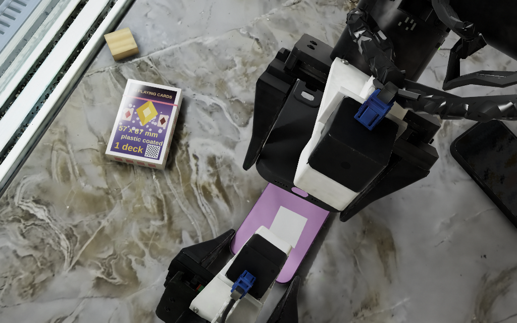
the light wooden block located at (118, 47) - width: 0.030 m
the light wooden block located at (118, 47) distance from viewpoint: 0.529 m
